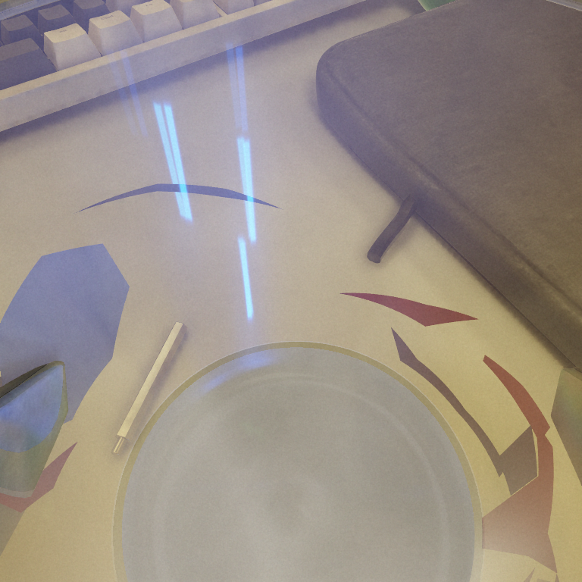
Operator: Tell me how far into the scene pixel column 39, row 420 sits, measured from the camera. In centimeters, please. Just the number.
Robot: 6.6
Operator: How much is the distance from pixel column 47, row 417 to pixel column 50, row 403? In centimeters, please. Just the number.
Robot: 0.2
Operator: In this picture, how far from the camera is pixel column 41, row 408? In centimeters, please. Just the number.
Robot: 6.6
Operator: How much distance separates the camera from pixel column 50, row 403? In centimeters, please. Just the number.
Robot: 6.9
